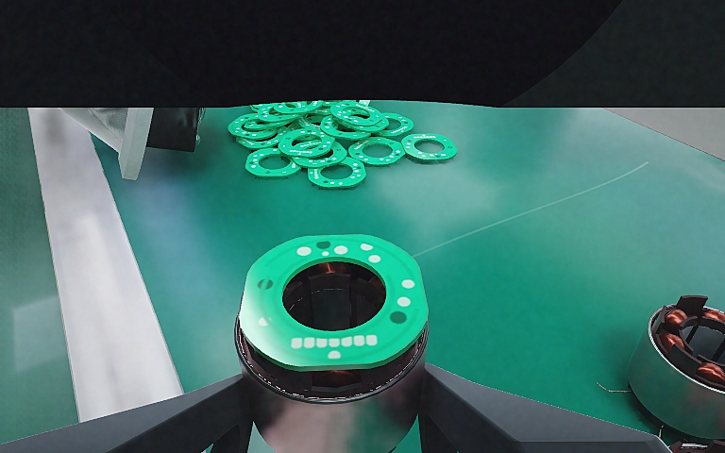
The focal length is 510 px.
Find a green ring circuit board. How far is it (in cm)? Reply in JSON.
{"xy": [375, 337], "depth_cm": 10.4}
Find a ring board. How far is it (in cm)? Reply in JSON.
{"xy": [355, 179], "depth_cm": 35.2}
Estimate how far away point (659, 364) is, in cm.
19.3
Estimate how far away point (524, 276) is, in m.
0.279
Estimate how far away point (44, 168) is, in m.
0.366
